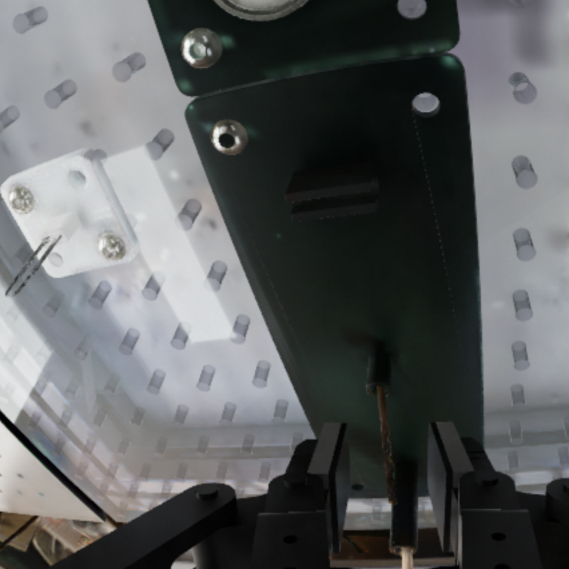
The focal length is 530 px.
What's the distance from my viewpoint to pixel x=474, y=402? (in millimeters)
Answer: 183
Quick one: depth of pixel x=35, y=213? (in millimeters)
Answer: 161
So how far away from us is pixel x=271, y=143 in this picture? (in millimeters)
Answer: 134
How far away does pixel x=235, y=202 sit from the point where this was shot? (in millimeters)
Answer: 148
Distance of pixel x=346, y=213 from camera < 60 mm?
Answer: Nope.
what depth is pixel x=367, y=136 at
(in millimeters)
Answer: 128
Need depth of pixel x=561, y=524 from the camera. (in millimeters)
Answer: 87
